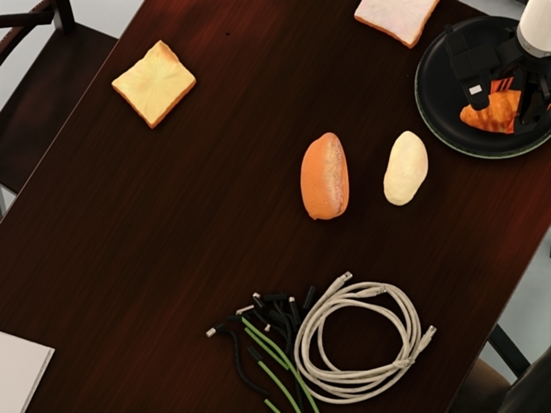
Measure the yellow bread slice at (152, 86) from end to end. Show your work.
Actual size ≈ 11.2 cm
Opposite edges: (131, 106), (179, 61)
Apparent size = √((179 − 131)² + (106 − 61)²) = 66 px
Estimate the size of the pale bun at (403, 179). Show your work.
Actual size ≈ 12.2 cm
Opposite edges: (397, 205), (416, 135)
Apparent size = √((416 − 397)² + (205 − 135)²) = 73 px
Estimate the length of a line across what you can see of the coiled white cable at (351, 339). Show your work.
Actual size ≈ 18.3 cm
Opposite edges: (313, 307), (399, 378)
Apparent size = √((399 − 313)² + (378 − 307)²) = 112 px
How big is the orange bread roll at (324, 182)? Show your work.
Actual size ≈ 13.7 cm
Opposite edges: (321, 137), (327, 219)
Apparent size = √((327 − 321)² + (219 − 137)²) = 82 px
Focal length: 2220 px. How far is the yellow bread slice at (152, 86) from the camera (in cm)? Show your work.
Distance = focal length × actual size ÷ apparent size = 2220 × 11.2 ÷ 66 = 376.7 cm
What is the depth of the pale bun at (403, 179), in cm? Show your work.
Distance = focal length × actual size ÷ apparent size = 2220 × 12.2 ÷ 73 = 371.0 cm
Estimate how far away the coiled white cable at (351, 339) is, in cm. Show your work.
Distance = focal length × actual size ÷ apparent size = 2220 × 18.3 ÷ 112 = 362.7 cm
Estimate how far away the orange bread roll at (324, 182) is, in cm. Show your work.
Distance = focal length × actual size ÷ apparent size = 2220 × 13.7 ÷ 82 = 370.9 cm
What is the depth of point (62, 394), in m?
3.567
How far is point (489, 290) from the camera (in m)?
3.597
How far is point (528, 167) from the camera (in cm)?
367.6
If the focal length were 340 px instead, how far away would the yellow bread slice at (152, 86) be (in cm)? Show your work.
Distance = focal length × actual size ÷ apparent size = 340 × 11.2 ÷ 66 = 57.7 cm
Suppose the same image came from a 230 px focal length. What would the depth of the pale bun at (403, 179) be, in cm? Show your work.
Distance = focal length × actual size ÷ apparent size = 230 × 12.2 ÷ 73 = 38.4 cm
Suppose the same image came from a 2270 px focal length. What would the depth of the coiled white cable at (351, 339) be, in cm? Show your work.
Distance = focal length × actual size ÷ apparent size = 2270 × 18.3 ÷ 112 = 370.9 cm
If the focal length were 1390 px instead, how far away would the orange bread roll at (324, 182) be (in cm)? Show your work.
Distance = focal length × actual size ÷ apparent size = 1390 × 13.7 ÷ 82 = 232.2 cm
